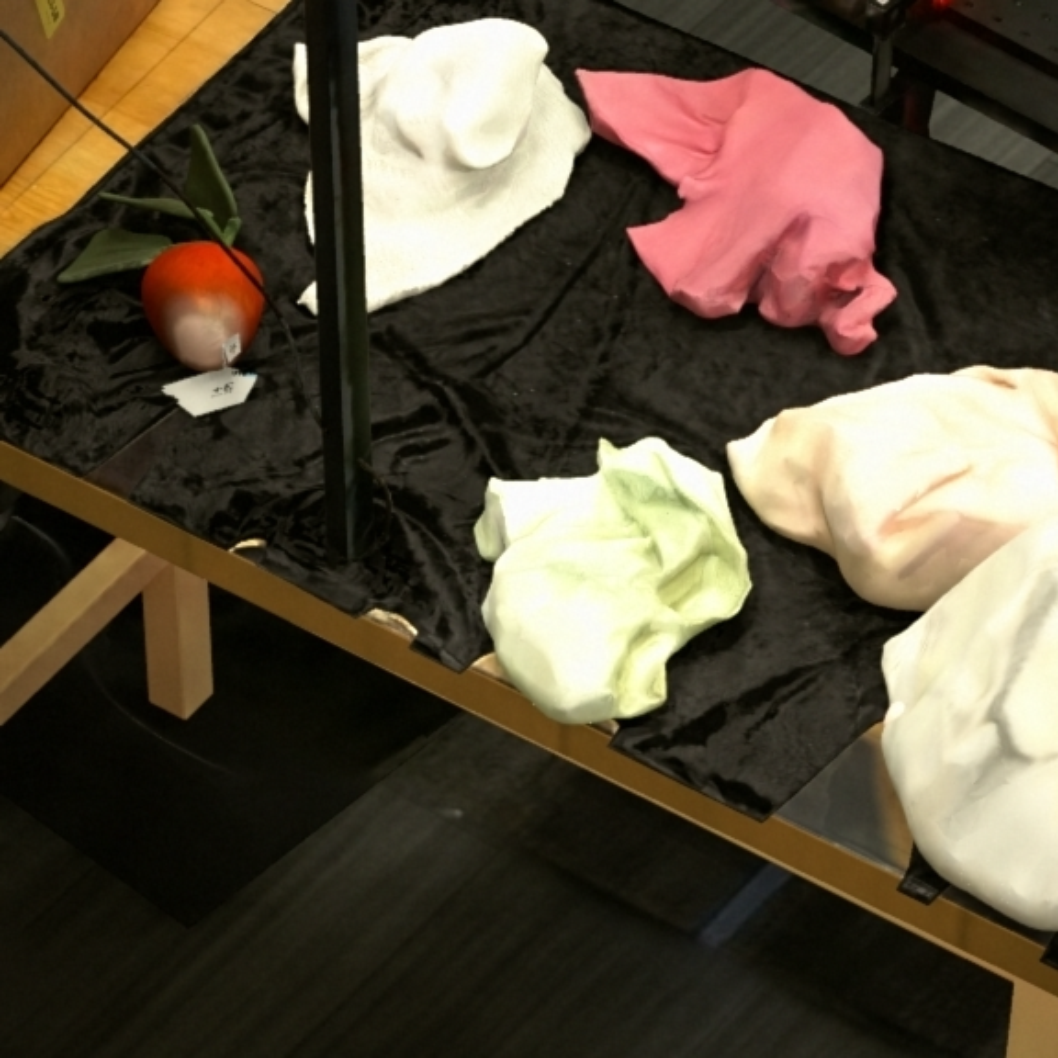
[request] How wide is the pale green clothing at (583, 603), so I know how far to open the claw (centimeters)? Leave out the unit.
[reply] 17
[request] Kindly provide the distance between the pink clothing at (766, 182) and the pale green clothing at (583, 603). I need it in centimeters. Leave out the unit.
[reply] 40
